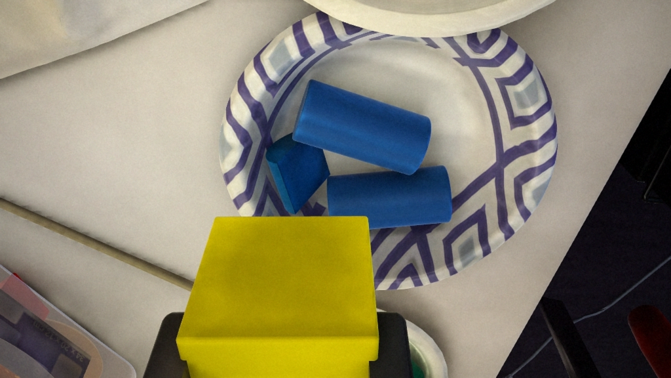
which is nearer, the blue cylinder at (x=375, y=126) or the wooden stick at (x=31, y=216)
blue cylinder

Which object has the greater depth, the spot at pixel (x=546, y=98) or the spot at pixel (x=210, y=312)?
spot at pixel (x=546, y=98)

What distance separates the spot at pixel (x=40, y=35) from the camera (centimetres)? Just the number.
22.3

